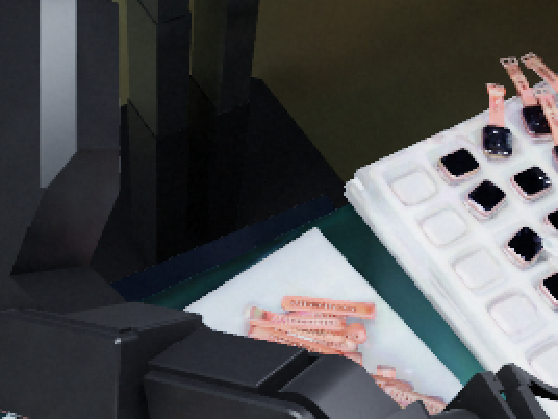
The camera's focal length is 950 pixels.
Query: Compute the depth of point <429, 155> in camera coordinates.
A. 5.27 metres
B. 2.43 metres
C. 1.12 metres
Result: C
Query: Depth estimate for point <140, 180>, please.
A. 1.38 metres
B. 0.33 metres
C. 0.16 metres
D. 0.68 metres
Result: A
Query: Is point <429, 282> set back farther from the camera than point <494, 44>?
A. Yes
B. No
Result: B
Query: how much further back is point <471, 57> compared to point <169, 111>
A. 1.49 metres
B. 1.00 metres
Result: B
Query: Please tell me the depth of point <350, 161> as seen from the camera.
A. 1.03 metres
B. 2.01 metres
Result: B
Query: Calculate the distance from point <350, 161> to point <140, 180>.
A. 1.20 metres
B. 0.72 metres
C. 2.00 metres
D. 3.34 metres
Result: B
